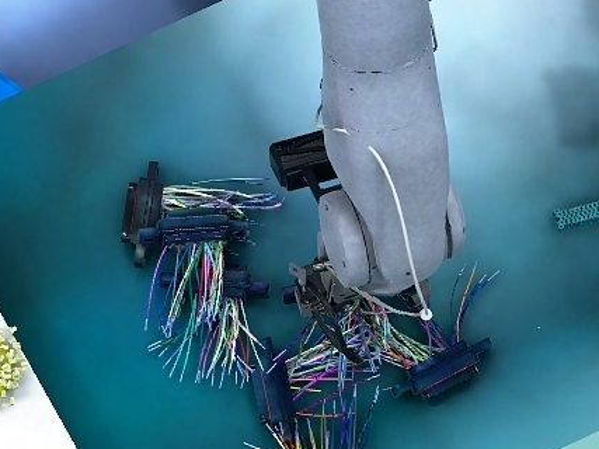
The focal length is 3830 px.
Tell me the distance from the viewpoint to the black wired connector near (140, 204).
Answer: 10.6 ft
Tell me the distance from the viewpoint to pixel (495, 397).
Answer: 10.5 ft
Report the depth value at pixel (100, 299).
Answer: 10.6 ft
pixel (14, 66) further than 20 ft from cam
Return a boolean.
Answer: false
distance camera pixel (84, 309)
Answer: 10.6 ft
